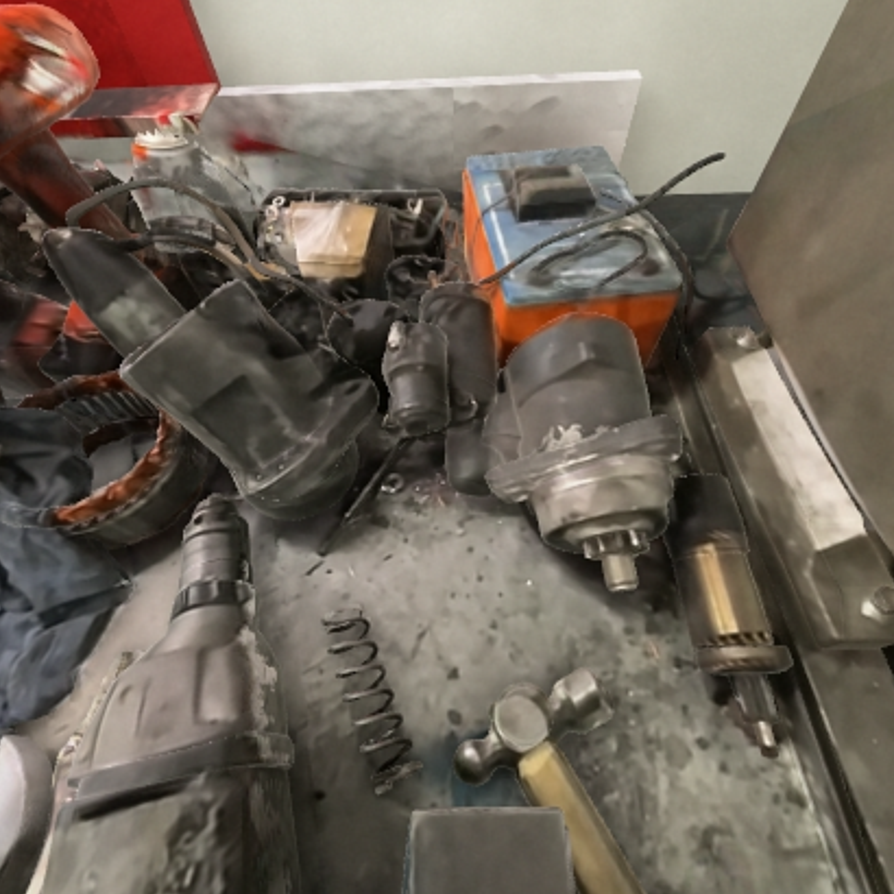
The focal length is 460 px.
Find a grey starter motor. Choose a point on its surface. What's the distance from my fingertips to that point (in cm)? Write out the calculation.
Where the fingertips would meet: at (468, 765), depth: about 6.4 cm
Grey starter motor: at (587, 487), depth: about 25.7 cm
Ahead = object depth - fingertip depth = 25.7 - 6.4 = 19.3 cm
Right of the fingertips: about 7.3 cm
Down from the fingertips: about -2.9 cm
Total distance = sqrt(ahead^2 + right^2 + down^2) = sqrt(19.3^2 + 7.3^2 + (-2.9)^2) = 20.8 cm
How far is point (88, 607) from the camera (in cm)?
29.3
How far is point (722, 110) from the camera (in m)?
0.477
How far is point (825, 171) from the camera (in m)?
0.241
